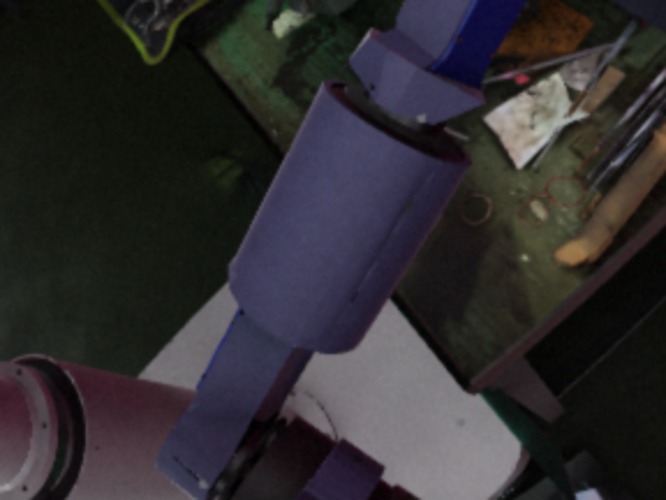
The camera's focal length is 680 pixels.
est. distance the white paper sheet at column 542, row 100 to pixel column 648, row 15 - 0.182 m
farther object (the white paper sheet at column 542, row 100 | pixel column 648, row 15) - the white paper sheet at column 542, row 100
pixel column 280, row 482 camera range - 0.291 m
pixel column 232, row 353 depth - 0.288 m
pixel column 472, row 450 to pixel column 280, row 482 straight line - 0.681 m
